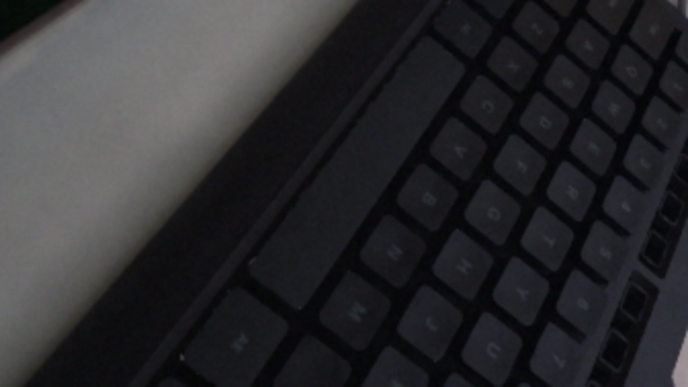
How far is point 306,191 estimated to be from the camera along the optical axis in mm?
133

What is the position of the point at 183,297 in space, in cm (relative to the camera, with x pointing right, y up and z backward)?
(-3.9, -2.5, -12.2)

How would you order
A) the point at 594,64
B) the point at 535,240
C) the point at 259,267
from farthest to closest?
the point at 594,64 > the point at 535,240 > the point at 259,267

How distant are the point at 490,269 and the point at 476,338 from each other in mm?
22

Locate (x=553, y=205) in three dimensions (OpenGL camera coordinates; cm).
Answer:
(6.6, -0.4, -15.7)

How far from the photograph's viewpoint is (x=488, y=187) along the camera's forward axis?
0.150 m

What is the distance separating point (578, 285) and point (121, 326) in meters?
0.128

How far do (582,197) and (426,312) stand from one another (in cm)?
6.7

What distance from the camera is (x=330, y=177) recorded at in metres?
0.136

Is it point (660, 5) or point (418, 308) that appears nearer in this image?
point (418, 308)

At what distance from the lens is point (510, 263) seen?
5.78 inches

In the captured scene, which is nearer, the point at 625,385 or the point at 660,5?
the point at 625,385

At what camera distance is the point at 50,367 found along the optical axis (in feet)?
0.381

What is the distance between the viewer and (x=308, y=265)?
0.129 meters

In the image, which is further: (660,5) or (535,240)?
(660,5)

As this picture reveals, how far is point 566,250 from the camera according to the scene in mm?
153

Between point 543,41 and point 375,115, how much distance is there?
0.232 feet

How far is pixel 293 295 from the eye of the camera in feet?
0.413

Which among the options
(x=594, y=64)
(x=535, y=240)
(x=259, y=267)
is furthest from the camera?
(x=594, y=64)

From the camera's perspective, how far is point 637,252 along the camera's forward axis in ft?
0.548

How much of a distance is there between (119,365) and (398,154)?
8.8 centimetres

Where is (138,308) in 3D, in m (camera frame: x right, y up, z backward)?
(-0.049, -0.027, -0.120)
